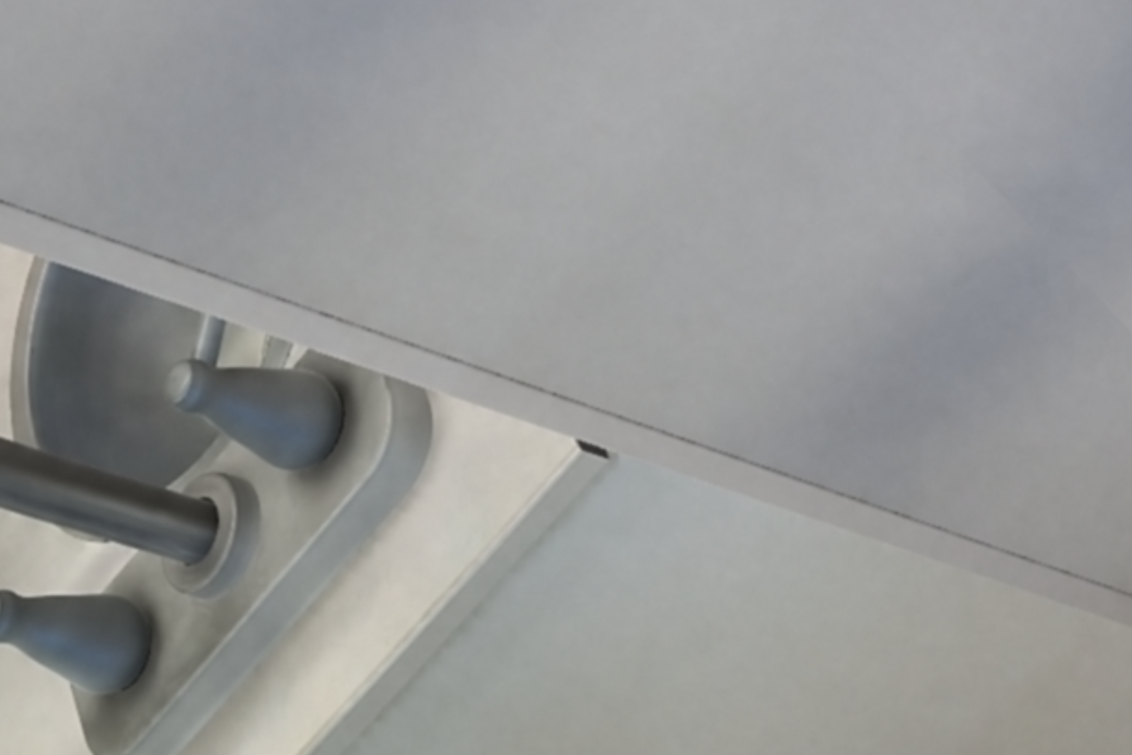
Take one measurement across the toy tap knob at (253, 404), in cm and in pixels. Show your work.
Physical size ≈ 2.4 cm
Endpoints: (234, 439), (275, 367)
Size in the image = √((275 − 234)² + (439 − 367)²) = 83 px
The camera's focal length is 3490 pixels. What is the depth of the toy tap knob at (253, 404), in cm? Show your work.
Depth = focal length × physical size / size in the image = 3490 × 2.4 / 83 = 100.9 cm
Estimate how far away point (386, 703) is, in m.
0.995
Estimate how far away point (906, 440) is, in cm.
100.2
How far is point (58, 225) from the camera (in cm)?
83.7
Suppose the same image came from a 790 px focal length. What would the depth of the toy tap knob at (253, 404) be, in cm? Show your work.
Depth = focal length × physical size / size in the image = 790 × 2.4 / 83 = 22.8 cm
